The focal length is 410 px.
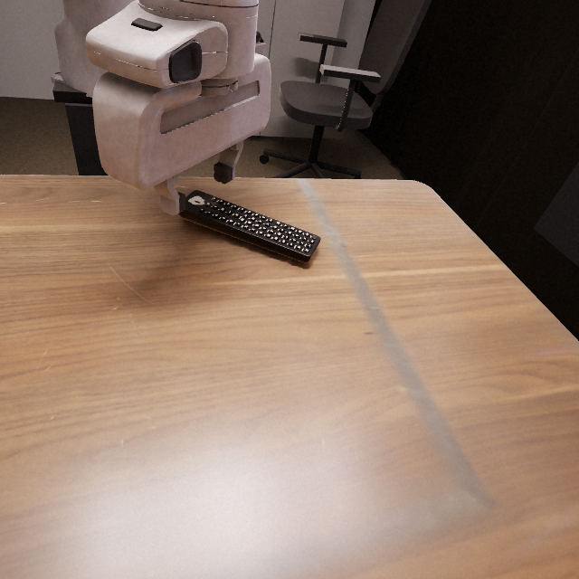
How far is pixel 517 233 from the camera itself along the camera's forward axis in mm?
1909

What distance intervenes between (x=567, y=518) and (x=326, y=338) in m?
0.22

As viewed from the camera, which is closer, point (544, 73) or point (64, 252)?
point (64, 252)

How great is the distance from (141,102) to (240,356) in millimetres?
207

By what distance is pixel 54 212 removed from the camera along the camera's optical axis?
1.485ft

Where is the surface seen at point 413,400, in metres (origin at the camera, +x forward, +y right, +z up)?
(0.347, 0.106, -0.094)

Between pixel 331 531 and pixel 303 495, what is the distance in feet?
0.09

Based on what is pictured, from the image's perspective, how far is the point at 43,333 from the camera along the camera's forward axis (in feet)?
1.10

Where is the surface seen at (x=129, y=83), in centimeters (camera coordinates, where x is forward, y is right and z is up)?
(28.0, -11.0, 14.1)

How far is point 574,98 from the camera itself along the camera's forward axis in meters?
1.61

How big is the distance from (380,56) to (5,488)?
224.4 centimetres

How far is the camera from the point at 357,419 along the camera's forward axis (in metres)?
0.33

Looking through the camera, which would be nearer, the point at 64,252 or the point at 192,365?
the point at 192,365

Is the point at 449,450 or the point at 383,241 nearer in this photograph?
the point at 449,450

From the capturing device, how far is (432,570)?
0.26m

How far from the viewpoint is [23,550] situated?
0.750 feet

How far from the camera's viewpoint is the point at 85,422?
0.943ft

